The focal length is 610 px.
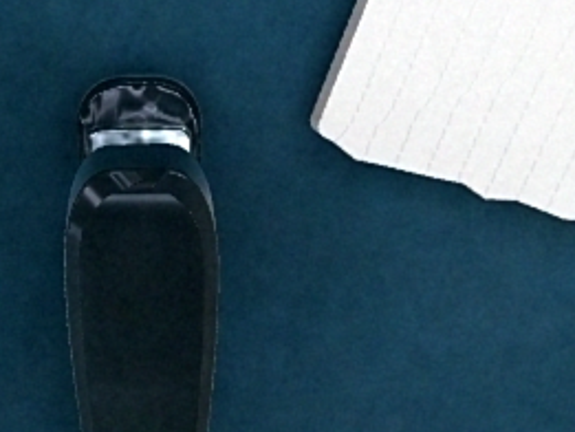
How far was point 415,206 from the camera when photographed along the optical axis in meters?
0.18

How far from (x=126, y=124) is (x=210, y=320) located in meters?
0.06

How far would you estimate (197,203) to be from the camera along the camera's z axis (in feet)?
0.34

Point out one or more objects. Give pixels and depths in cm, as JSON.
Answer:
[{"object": "black stapler", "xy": [126, 228], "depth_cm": 10.2}]

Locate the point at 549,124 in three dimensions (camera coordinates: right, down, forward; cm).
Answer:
(6.0, -2.3, 16.9)

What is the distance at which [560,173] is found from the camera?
174mm

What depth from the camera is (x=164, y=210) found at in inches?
4.00

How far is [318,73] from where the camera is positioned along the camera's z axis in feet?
0.52

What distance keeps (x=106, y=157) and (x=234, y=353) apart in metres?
0.10

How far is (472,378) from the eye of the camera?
0.20m

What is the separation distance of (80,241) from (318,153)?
0.267 feet

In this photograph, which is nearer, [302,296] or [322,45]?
[322,45]

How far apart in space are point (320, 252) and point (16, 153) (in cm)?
8.7

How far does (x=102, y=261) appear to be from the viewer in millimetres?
104

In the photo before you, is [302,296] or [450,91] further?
[302,296]

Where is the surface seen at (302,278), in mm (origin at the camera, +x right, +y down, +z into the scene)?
(2, 17, 180)

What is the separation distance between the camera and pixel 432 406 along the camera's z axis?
20.5 cm
